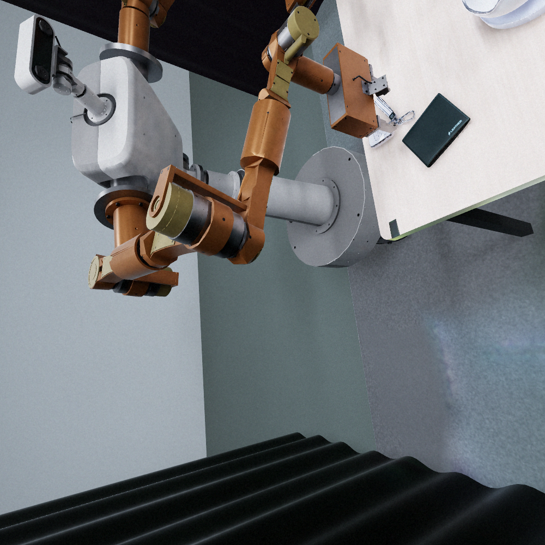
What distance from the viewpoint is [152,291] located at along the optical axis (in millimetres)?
746

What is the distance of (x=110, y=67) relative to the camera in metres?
0.81

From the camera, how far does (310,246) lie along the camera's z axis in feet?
5.03

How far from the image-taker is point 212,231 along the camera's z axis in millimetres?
383

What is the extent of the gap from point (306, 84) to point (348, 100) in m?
0.08

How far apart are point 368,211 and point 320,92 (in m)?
0.74

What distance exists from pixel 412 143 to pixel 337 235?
68.3 cm

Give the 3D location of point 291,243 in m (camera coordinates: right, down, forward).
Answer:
(0.097, -0.153, 1.673)

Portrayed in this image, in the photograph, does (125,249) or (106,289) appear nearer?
(125,249)

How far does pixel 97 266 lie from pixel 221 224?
41.8 cm

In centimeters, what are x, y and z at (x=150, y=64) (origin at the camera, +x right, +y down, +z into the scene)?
(-34.5, -58.8, 91.2)

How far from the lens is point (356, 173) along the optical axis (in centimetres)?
130.5

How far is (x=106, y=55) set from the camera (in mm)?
884

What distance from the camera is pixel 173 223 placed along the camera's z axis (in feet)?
1.18

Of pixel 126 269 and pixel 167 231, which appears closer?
pixel 167 231

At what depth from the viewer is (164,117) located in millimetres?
938

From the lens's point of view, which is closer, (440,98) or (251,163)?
(251,163)
